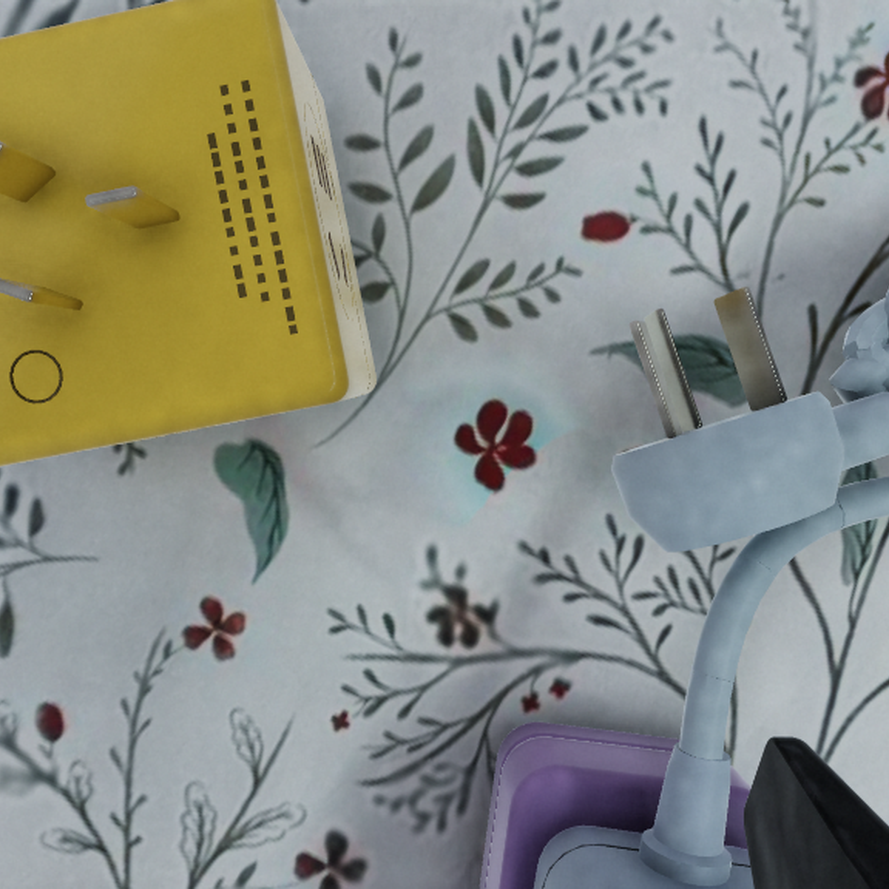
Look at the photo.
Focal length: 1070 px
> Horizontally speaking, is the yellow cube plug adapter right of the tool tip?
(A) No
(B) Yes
A
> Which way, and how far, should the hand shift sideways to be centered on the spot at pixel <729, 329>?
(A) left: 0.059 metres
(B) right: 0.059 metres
B
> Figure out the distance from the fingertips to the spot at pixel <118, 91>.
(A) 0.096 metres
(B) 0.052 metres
A
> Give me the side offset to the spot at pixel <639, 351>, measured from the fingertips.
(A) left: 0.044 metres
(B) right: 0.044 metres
B
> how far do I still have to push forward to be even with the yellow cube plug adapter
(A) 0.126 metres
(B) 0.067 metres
B
